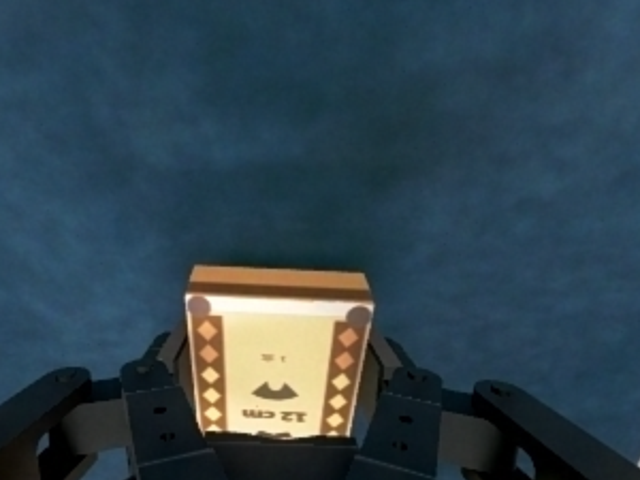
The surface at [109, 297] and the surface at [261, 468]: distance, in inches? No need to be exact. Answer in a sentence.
It comes to 5 inches.
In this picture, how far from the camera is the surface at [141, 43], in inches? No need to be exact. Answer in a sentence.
The camera is 5 inches from the surface at [141, 43].
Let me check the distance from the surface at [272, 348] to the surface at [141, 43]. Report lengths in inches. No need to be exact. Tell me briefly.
Roughly 4 inches in a straight line.
